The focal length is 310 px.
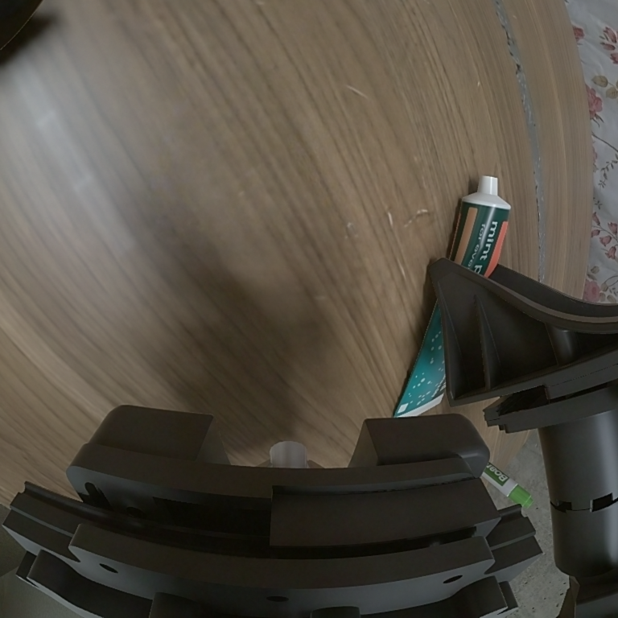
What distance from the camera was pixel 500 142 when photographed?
0.571 ft

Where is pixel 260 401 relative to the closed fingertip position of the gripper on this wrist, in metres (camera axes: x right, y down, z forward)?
(-0.014, -0.034, 0.006)

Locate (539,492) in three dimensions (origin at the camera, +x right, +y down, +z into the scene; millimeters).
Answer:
(597, 476, 561)

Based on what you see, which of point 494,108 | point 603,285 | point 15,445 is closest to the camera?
point 15,445

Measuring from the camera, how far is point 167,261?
0.348 feet

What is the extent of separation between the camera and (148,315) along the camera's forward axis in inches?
4.30

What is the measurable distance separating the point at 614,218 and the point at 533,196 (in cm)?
33.2

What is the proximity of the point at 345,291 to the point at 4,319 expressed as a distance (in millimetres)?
151

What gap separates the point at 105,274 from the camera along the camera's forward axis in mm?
95

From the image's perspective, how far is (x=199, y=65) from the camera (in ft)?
0.272

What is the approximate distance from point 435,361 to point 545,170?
222 millimetres

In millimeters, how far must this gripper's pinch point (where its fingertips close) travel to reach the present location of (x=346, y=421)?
58

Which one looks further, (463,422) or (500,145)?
(500,145)

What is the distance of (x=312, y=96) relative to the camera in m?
0.107

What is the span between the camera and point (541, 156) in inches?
8.35

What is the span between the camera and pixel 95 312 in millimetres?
98

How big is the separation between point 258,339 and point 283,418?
0.053m

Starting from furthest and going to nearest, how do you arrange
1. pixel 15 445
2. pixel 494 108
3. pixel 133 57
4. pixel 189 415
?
pixel 494 108
pixel 15 445
pixel 133 57
pixel 189 415

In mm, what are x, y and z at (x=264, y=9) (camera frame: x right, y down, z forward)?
(-17, -116, 82)

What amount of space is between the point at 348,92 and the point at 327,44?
0.024 metres

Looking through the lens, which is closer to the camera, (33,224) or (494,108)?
(33,224)

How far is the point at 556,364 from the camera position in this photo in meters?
0.104

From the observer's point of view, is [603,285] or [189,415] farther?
[603,285]

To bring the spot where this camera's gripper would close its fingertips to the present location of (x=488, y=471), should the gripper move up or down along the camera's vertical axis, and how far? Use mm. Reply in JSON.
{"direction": "down", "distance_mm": 94}

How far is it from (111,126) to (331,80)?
0.088m

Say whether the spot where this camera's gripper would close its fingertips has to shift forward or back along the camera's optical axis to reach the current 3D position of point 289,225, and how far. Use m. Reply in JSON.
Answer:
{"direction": "back", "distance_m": 0.021}

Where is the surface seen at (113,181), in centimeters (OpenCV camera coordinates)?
(-6.6, -4.3, 8.6)
